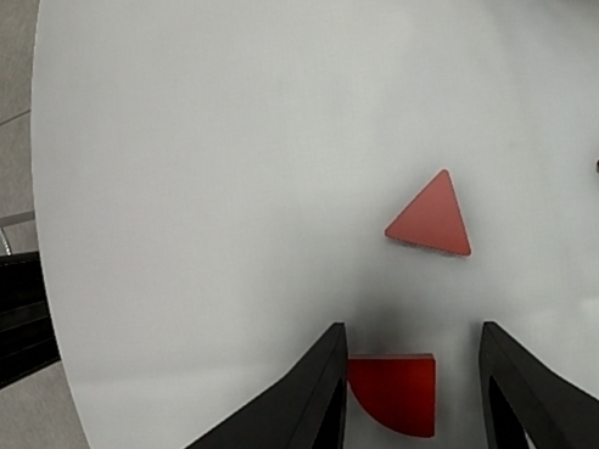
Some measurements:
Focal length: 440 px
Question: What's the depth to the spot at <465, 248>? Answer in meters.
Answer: Close to 0.110 m.

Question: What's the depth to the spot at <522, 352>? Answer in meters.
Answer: Close to 0.080 m.

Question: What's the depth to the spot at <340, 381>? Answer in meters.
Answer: Close to 0.102 m.

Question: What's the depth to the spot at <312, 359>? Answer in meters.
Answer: Close to 0.088 m.

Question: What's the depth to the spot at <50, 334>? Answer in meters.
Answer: Close to 0.356 m.

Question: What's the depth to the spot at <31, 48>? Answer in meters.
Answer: Close to 1.037 m.

